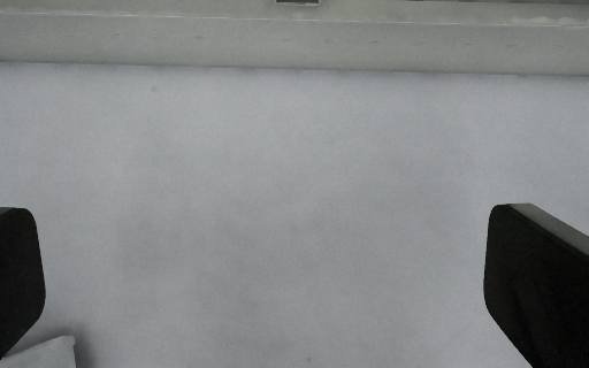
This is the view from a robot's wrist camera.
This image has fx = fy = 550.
How long is a straight line from the fingertips to pixel [199, 2]? Round it. Tell me briefly.
roughly 18 centimetres
Along the viewing direction, how far away is pixel [316, 248]? Round it. Tell me briefly.
The camera is 27 centimetres from pixel [316, 248].
In this picture, pixel [316, 248] is left of the gripper or right? Tell me briefly.
Looks like right.
what sideways move puts the gripper in line with pixel [587, 120]? Round it. Tell me briefly.
16 centimetres to the right, approximately.
gripper pushed 40 centimetres where it points... still short of pixel [587, 120]? Write 1 for yes and 0 for no.
0
how far is pixel [316, 248] off the gripper line vertically in the hand cam
Round it. Tell me briefly.
Should be 6 centimetres down.
